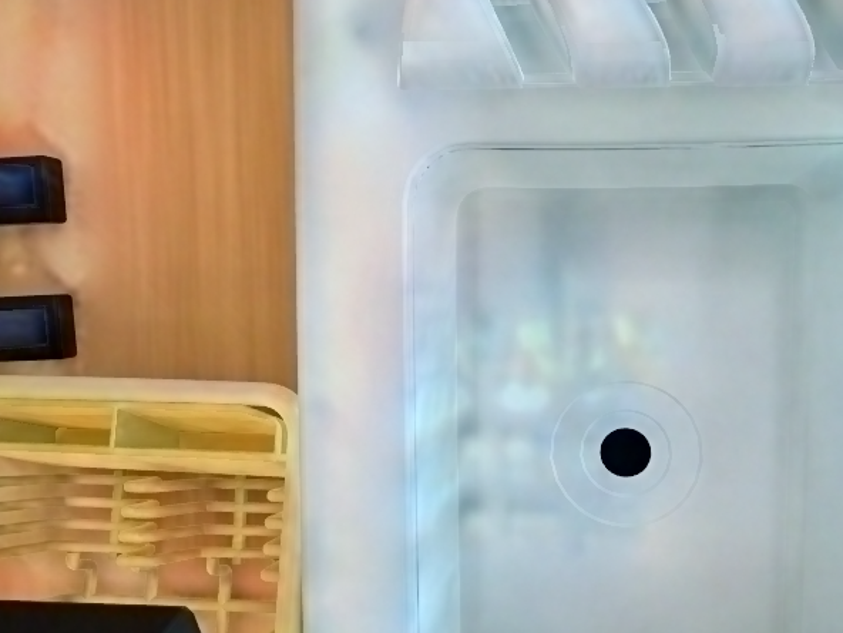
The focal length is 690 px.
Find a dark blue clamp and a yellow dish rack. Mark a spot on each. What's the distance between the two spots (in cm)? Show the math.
Dark blue clamp: at (50, 332), depth ≈ 25.6 cm
Yellow dish rack: at (50, 434), depth ≈ 26.4 cm
Gap across the image ≈ 3.9 cm
Depth gap = 26.4 − 25.6 = 0.8 cm
Total distance = √(gap across the image² + depth gap²) = √(3.9² + 0.8²) = 4.0 cm
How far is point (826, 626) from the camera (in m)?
0.206
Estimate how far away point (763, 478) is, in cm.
22.4
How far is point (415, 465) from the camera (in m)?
0.181
